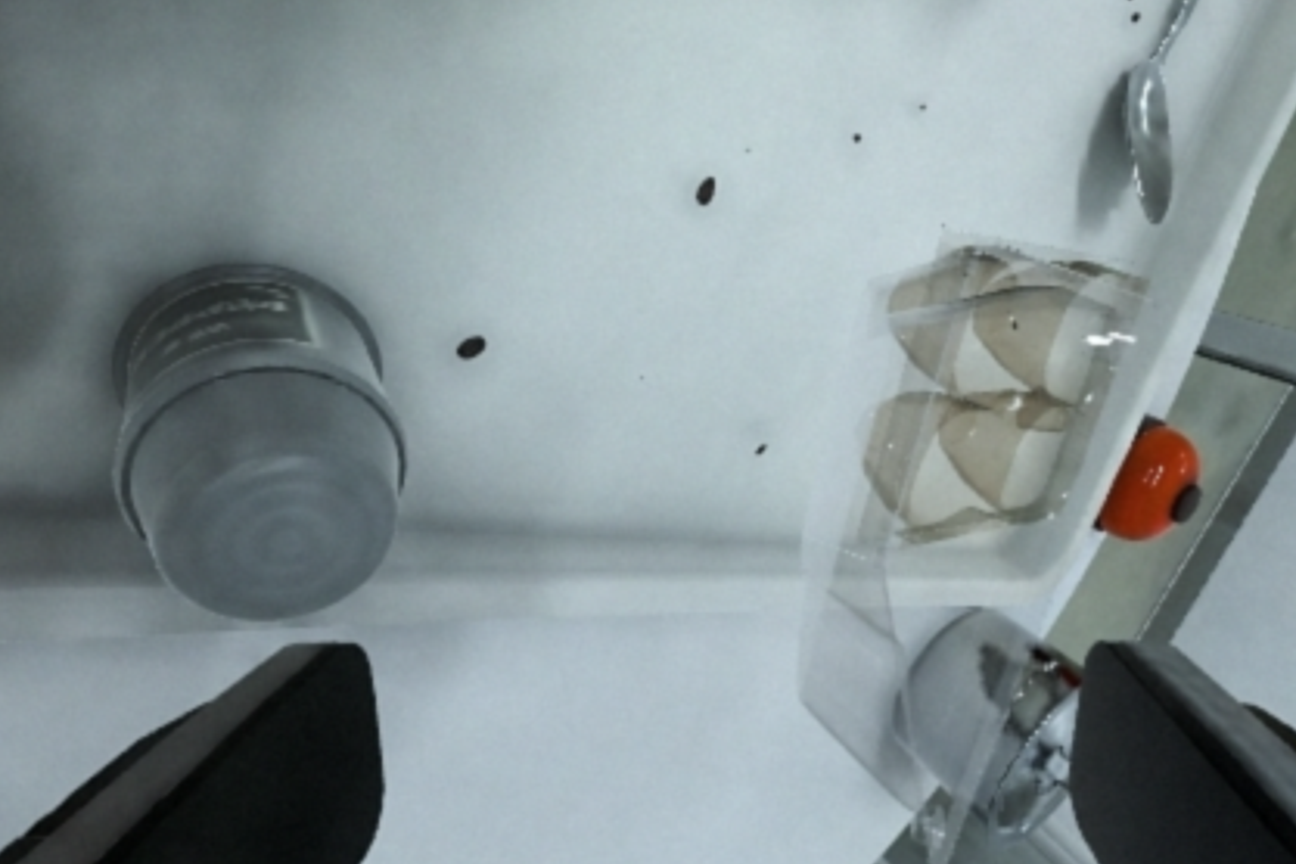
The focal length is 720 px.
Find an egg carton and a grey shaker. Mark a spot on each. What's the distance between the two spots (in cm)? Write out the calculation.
Egg carton: pixel (986, 362), depth ≈ 10.7 cm
Grey shaker: pixel (278, 517), depth ≈ 9.6 cm
Offset across the image ≈ 10.1 cm
Depth offset = 10.7 − 9.6 = 1.1 cm
Straight-line distance = √(offset across the image² + depth offset²) = √(10.1² + 1.1²) = 10.2 cm
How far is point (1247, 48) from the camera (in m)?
0.30
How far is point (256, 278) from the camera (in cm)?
14.0
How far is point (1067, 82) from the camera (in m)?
0.26
